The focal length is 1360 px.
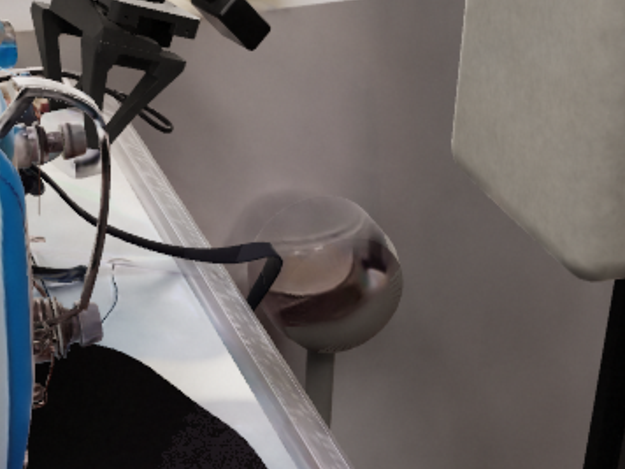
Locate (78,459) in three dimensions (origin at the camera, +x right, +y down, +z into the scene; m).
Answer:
(-0.113, 0.109, 0.669)

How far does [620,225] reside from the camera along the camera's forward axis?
68.6 cm

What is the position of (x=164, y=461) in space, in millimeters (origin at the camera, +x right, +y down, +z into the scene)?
(-72, 110, 670)

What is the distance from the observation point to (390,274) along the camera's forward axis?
1.246 m

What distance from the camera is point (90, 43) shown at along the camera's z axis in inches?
32.96

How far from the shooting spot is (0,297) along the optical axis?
466 millimetres

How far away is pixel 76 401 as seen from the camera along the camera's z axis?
2.333 feet

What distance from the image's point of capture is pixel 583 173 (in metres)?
0.679

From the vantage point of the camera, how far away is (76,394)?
717 millimetres

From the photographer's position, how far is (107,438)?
2.245 feet
